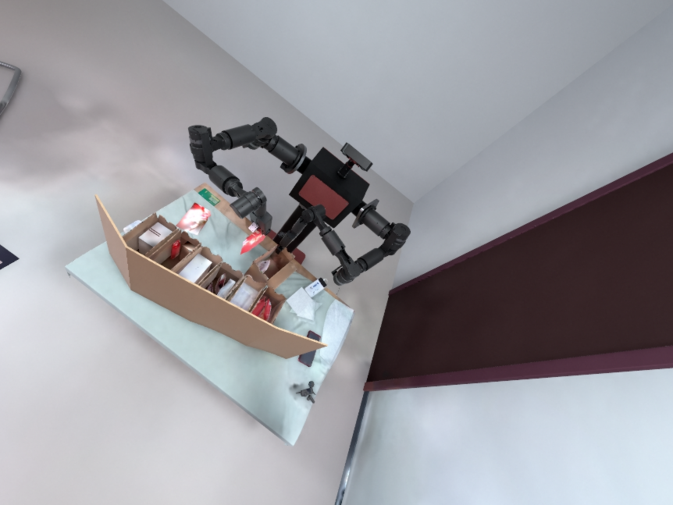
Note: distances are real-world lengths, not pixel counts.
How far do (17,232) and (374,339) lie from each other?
2.44 m

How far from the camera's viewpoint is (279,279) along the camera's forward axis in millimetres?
1361

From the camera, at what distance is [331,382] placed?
198.0 cm

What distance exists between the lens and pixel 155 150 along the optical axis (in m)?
2.00

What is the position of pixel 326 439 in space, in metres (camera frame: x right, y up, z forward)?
(-0.080, -1.201, 1.800)

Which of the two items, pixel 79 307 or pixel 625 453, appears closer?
pixel 625 453

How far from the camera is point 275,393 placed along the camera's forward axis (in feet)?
4.13

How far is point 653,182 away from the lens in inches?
51.35

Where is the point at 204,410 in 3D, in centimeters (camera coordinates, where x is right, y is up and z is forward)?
(-74.9, -87.7, 150.5)

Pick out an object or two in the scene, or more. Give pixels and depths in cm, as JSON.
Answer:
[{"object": "brown cardboard panel", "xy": [261, 338], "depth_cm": 110.9}, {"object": "red white packet", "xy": [194, 215], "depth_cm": 139.7}, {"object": "large translucent sheet", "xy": [332, 332], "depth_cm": 155.6}]

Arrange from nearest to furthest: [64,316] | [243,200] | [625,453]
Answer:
[243,200]
[625,453]
[64,316]

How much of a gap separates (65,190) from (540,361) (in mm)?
2712

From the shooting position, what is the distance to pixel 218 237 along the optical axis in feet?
4.68

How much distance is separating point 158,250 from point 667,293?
1896 mm

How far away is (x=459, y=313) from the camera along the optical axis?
1779 mm

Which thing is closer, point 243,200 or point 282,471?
point 243,200

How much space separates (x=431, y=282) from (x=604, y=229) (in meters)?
1.07

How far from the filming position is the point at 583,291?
126.3 centimetres
